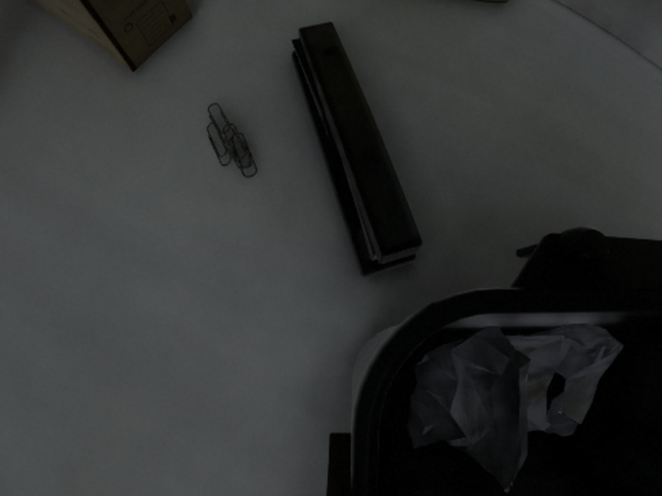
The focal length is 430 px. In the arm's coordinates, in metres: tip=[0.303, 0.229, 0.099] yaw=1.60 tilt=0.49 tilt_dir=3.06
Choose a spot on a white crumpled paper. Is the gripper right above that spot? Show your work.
White crumpled paper: pixel (488, 383)
Spot straight below the gripper: (345, 391)
Error right in the image ≈ 0.077 m
Error up in the image ≈ 0.009 m
Image right, in the arm's axes = (cos(yaw), sin(yaw)) = (cos(1.60), sin(1.60)) = (-0.029, 1.000)
Image up, in the arm's axes = (-sin(yaw), cos(yaw)) = (-1.000, -0.029)
Move = error right × image right + error up × image up = 0.077 × (-0.029, 1.000) + 0.009 × (-1.000, -0.029) = (-0.011, 0.077) m
New position = tip + move = (0.303, 0.229) + (-0.011, 0.077) = (0.292, 0.306) m
Distance to move = √((-0.011)² + 0.077²) = 0.078 m
Lined up (within 0.02 m)? 0.078 ≥ 0.02, so no
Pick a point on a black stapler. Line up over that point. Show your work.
Black stapler: pixel (367, 171)
Spot straight below the gripper: (345, 391)
Error right in the image ≈ 0.010 m
Error up in the image ≈ 0.123 m
Image right, in the arm's axes = (cos(yaw), sin(yaw)) = (cos(1.60), sin(1.60)) = (-0.029, 1.000)
Image up, in the arm's axes = (-sin(yaw), cos(yaw)) = (-1.000, -0.029)
Move = error right × image right + error up × image up = 0.010 × (-0.029, 1.000) + 0.123 × (-1.000, -0.029) = (-0.123, 0.006) m
New position = tip + move = (0.303, 0.229) + (-0.123, 0.006) = (0.180, 0.235) m
Distance to move = √((-0.123)² + 0.006²) = 0.123 m
Lined up already (within 0.02 m)? 0.123 ≥ 0.02, so no
